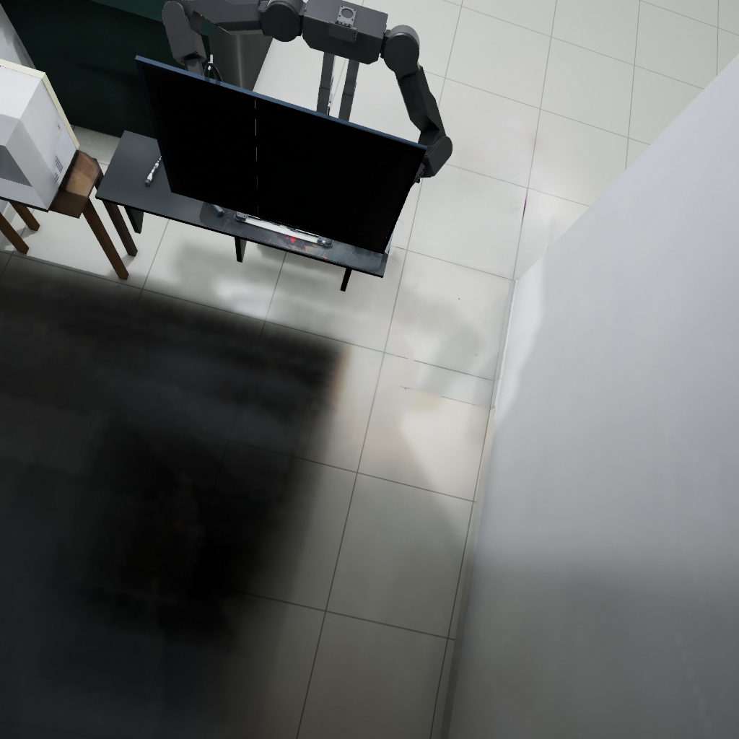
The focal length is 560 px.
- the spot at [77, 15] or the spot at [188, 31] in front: The spot at [188, 31].
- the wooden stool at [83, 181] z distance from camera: 207 cm.
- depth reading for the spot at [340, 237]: 195 cm.
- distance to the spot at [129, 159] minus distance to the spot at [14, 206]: -43 cm.
